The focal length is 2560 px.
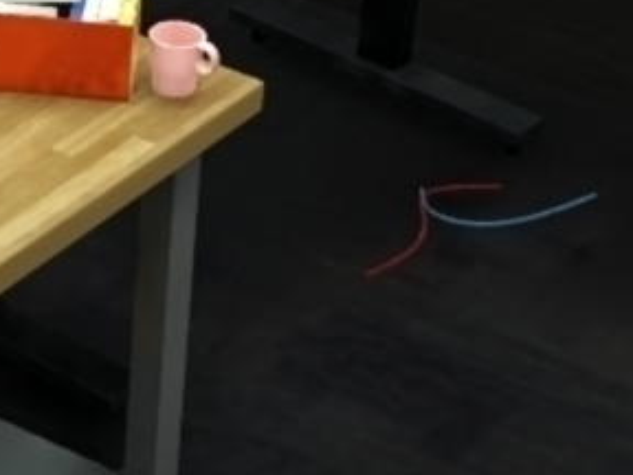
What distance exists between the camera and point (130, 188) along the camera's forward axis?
263.8 cm

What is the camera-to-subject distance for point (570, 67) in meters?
4.473

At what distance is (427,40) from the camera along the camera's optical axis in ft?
14.799

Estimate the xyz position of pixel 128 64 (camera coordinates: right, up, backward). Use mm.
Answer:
(-201, 185, -2729)

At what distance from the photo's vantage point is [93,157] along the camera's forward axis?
2650 millimetres

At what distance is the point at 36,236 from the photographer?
2511 millimetres

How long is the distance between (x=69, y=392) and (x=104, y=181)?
35.09 inches

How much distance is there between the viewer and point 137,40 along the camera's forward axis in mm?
2804

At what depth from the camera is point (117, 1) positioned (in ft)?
9.027

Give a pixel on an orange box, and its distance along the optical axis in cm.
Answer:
(75,47), 271.9 cm

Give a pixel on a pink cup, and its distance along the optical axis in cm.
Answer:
(165, 40), 278.7 cm

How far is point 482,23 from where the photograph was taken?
180.60 inches

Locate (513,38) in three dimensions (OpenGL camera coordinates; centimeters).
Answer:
(34.8, 35.3, -454.6)
